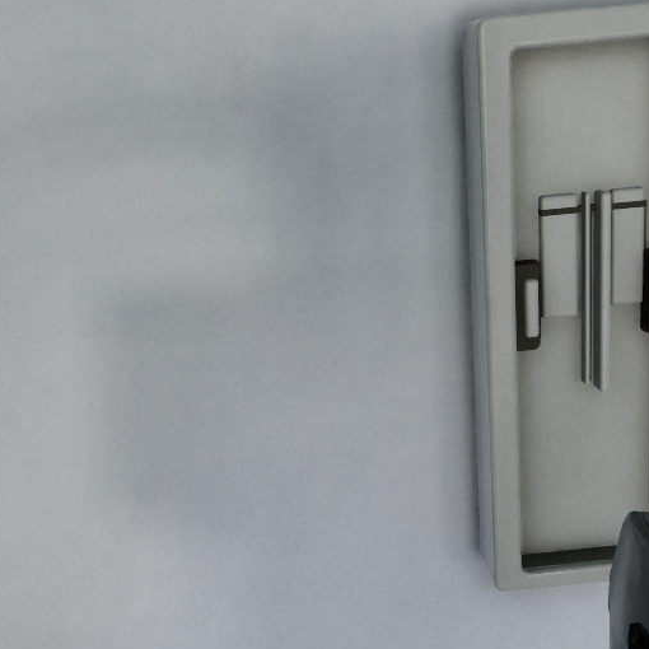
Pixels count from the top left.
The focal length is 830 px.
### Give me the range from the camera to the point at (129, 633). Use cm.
26.2 cm

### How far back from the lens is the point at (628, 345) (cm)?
23.8 cm

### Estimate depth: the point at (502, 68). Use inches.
8.1 in

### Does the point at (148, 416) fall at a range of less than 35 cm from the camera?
yes

